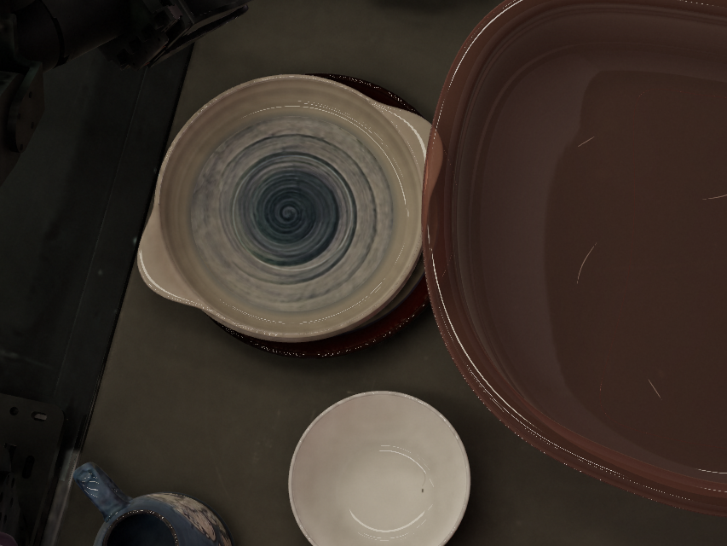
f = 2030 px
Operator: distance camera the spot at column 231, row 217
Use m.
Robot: Approximately 1.41 m
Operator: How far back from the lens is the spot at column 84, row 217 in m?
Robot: Approximately 1.44 m
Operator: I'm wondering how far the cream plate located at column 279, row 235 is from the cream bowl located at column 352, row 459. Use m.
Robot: Approximately 0.16 m
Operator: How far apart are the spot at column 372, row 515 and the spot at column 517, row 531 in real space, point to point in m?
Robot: Approximately 0.10 m
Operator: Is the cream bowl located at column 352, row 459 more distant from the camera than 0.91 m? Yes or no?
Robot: Yes
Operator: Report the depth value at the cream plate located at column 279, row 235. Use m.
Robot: Approximately 1.40 m
